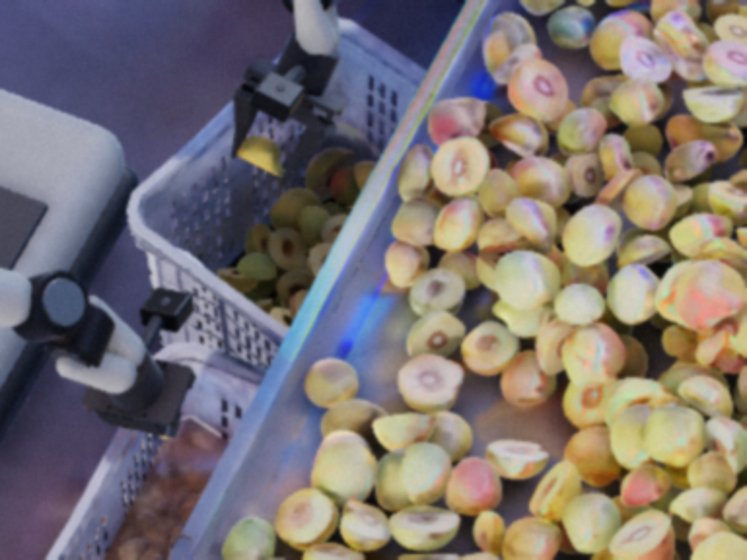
From the image, the width of the peach at <423, 489> is estimated at 0.05 meters.
